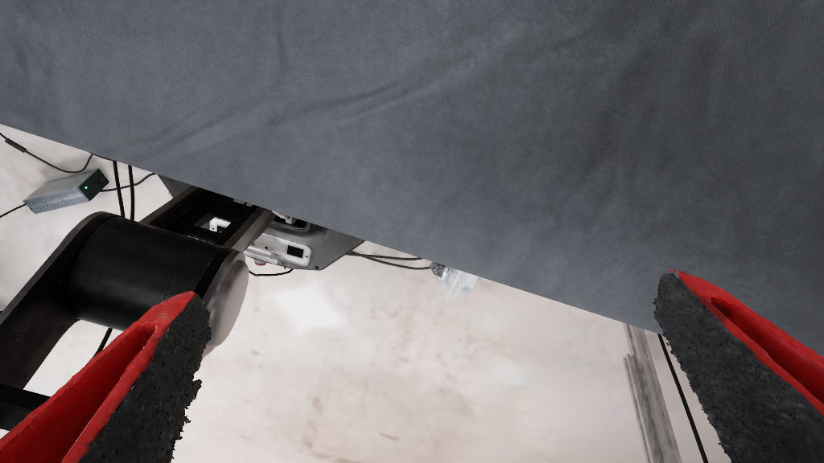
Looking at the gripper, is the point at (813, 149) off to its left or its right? Right.
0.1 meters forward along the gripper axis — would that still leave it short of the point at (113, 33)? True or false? True.
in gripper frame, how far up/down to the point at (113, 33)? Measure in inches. Up 1.3 inches.
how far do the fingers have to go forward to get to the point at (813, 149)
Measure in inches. 4.5 inches.
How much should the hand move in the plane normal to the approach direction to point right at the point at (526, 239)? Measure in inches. Right 2.4 inches, down 2.7 inches.
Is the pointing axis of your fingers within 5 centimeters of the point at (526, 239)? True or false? False.
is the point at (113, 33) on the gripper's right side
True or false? False.
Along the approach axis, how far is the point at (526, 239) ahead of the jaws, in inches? 5.6 inches.
